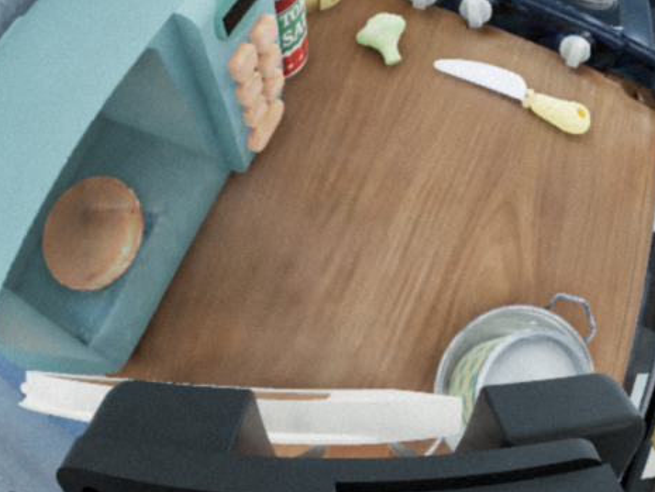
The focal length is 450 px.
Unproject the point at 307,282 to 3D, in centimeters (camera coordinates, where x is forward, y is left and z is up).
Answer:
(27.2, 1.2, -2.2)

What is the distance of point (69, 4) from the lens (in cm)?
16.4

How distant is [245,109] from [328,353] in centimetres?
14.9

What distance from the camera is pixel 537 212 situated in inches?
11.20

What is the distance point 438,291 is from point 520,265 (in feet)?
0.195

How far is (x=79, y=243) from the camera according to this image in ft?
0.807

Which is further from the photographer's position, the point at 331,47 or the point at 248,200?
the point at 331,47

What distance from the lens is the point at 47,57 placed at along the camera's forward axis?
15.5 cm

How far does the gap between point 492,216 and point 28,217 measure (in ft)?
0.866

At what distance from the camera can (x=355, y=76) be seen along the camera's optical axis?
0.319 m

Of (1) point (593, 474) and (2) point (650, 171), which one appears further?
(2) point (650, 171)

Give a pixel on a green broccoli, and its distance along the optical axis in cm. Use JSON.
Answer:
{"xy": [390, 26], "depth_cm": 29.9}

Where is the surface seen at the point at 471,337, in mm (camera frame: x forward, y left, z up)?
(258, -87, -57)

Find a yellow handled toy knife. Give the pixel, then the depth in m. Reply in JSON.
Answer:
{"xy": [550, 106], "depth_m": 0.293}

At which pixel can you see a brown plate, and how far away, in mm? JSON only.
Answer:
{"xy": [89, 227], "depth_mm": 249}

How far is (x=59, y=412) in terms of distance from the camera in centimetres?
11.9

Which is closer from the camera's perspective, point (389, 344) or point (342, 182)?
point (389, 344)

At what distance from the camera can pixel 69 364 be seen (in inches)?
7.45

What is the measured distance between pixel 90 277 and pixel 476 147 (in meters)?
0.270

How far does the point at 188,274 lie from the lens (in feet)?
0.901
